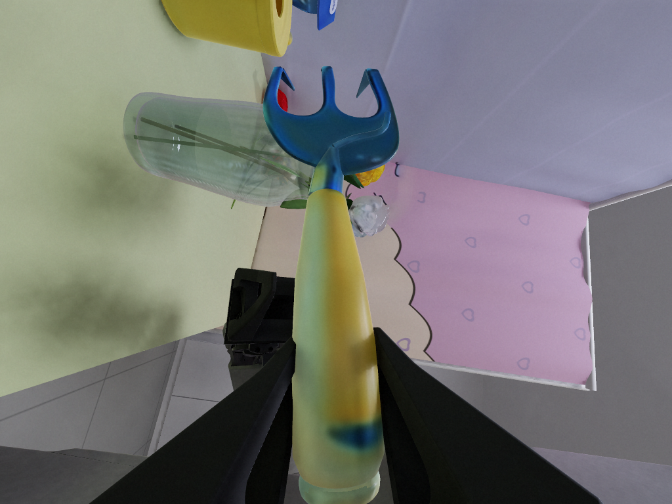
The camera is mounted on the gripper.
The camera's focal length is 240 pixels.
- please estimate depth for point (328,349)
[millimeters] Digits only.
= 86
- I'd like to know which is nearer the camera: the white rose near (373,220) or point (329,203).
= point (329,203)
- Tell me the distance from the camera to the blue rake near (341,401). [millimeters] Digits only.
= 80
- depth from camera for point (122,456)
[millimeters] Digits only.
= 252
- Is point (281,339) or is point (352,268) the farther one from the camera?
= point (281,339)
